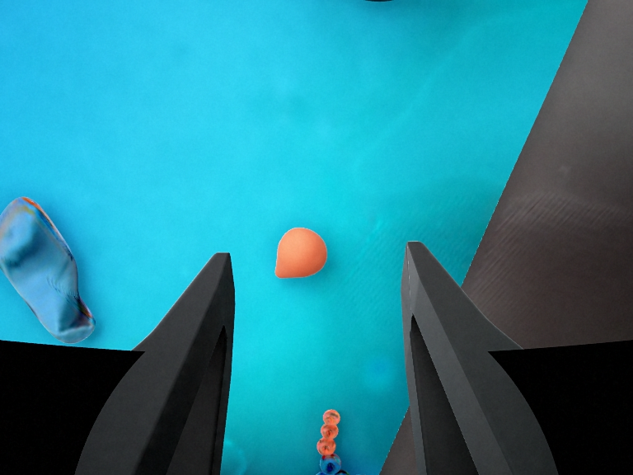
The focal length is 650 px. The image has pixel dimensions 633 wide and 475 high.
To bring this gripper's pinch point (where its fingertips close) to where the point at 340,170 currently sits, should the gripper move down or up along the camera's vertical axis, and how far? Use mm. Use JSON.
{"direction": "up", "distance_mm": 24}

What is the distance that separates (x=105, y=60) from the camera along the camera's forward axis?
169 millimetres

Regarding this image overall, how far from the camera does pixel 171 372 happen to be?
0.295 ft

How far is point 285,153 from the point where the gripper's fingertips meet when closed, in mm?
48

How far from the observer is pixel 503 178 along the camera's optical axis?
174 mm

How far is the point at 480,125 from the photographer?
17.1 cm

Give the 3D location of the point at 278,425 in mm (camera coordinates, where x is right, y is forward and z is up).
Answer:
(-11, 186, -53)

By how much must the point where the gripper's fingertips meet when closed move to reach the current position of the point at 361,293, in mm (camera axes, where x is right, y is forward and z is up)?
(12, 44, -9)

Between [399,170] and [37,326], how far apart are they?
108 millimetres

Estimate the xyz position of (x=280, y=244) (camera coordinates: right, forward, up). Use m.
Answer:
(-0.009, 0.169, -0.002)

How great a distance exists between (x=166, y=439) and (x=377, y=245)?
10.2 cm

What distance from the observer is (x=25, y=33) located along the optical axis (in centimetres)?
16.7

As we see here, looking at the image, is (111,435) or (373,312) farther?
(373,312)

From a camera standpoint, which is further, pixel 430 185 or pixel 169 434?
pixel 430 185

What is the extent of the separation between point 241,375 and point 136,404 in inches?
4.00

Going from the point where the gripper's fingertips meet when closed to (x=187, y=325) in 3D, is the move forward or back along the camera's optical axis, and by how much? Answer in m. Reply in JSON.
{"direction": "back", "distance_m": 0.033}

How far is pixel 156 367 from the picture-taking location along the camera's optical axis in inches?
3.59

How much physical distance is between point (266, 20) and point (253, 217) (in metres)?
0.051

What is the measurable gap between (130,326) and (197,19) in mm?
84

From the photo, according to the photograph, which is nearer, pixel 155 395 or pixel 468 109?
pixel 155 395

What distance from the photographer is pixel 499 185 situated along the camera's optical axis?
0.571 feet

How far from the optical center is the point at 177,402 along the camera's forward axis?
89 mm

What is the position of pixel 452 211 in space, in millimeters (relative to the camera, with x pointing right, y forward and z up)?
(36, 175, 7)

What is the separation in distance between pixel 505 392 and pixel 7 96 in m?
0.148

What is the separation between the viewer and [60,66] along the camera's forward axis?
0.169m
